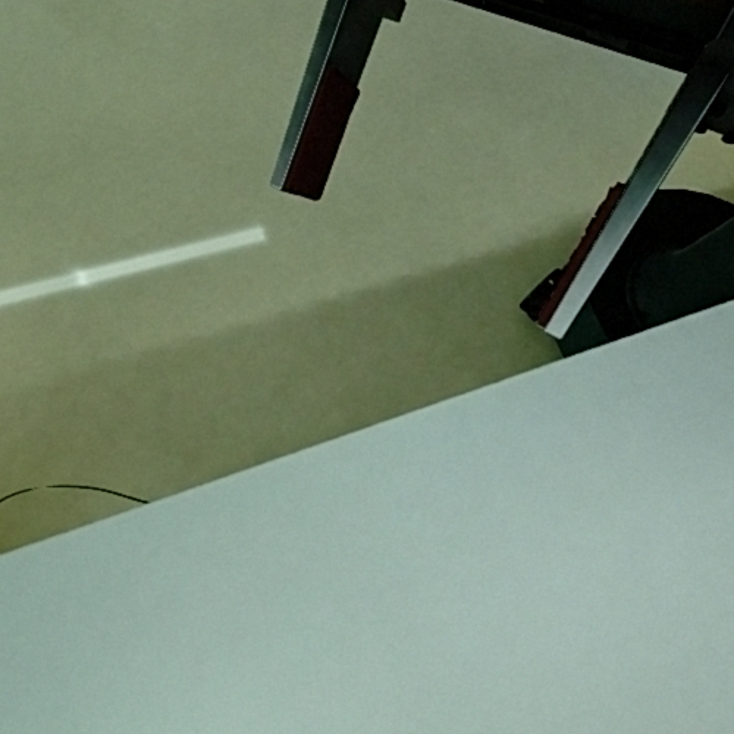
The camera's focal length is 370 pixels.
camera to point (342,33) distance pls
97 millimetres
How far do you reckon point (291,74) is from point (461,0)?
1414 millimetres
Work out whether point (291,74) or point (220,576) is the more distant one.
Point (291,74)
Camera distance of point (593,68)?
1021 millimetres
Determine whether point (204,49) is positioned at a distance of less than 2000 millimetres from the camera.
Yes
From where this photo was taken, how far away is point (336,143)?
119 millimetres
